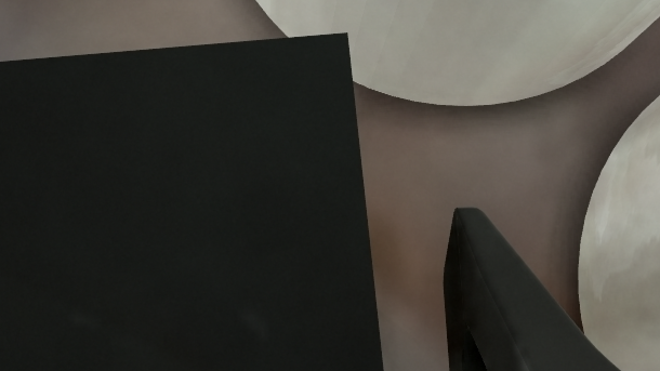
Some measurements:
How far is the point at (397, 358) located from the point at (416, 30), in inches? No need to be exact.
around 3in
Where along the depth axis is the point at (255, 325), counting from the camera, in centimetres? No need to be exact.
around 10cm
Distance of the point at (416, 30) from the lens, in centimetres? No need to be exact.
around 17cm
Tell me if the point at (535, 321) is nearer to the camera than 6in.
yes
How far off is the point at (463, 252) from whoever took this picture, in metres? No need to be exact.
around 0.13m
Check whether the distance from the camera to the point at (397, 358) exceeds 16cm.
yes
